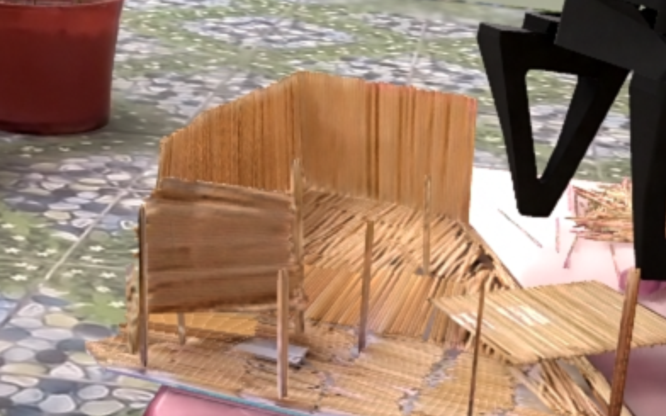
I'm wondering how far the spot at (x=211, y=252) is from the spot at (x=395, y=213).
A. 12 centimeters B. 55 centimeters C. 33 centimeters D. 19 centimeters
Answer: D
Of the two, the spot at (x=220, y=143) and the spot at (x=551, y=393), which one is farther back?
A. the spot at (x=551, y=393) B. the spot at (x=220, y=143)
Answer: B
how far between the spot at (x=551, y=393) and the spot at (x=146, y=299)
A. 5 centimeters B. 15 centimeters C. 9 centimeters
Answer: B
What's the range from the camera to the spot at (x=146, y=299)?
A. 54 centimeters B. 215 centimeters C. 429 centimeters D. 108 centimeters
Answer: A
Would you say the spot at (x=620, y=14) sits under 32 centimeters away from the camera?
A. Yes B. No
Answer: B
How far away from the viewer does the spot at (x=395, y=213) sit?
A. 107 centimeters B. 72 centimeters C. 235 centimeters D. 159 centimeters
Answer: B
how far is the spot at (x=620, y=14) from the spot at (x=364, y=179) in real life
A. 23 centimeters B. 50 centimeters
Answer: A
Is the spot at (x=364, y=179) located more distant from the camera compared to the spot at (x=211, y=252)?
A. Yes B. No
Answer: A
